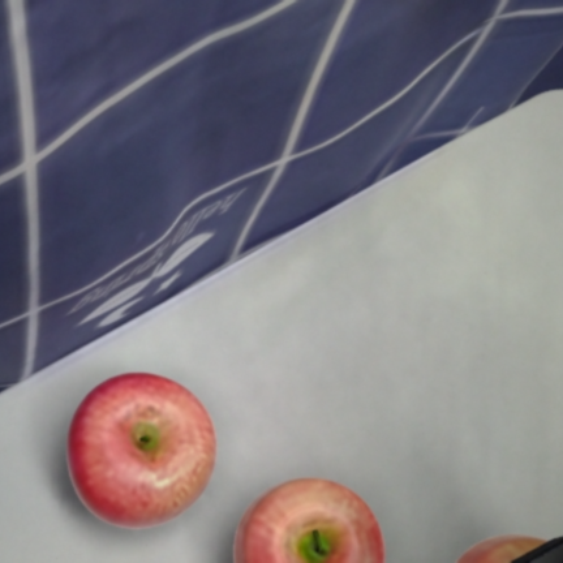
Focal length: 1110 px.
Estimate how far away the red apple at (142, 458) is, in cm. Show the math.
Physical size ≈ 8.0 cm
Opposite edges: (142, 372), (142, 528)
Size in pixels = 528 − 372 = 156 px
Distance from the camera = focal length × physical size ÷ size in pixels = 1110 × 8.0 ÷ 156 = 56.9 cm
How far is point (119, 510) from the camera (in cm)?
55.9
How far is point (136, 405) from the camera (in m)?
0.570
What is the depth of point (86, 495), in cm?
56.4
